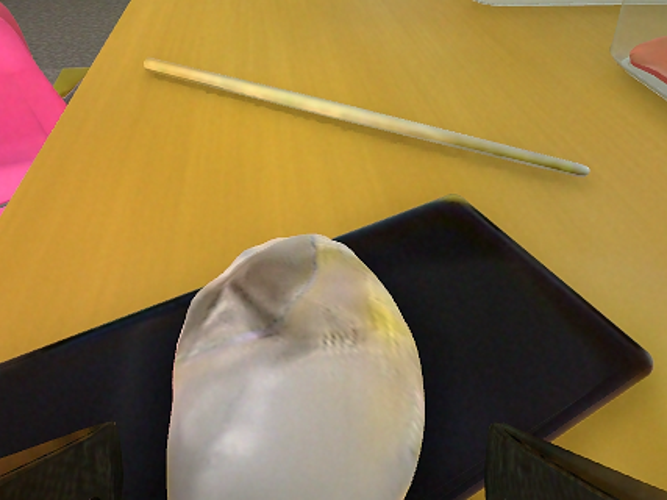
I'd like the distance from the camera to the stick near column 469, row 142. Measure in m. About 0.177 metres.
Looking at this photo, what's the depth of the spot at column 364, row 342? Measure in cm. That's 8.6 centimetres.
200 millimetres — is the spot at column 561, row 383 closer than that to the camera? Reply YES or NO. YES.
